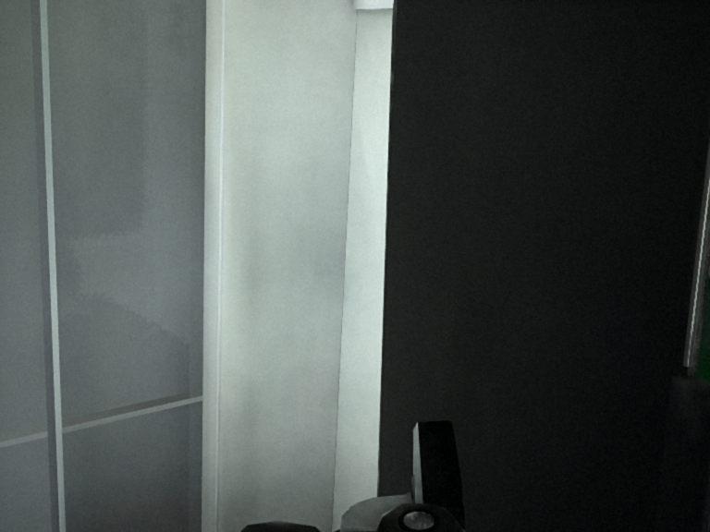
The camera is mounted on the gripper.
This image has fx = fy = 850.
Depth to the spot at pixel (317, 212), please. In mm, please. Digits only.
592
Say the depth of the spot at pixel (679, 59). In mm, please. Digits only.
140
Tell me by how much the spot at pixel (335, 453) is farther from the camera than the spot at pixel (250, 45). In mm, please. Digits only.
124
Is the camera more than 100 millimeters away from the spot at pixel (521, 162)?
Yes.
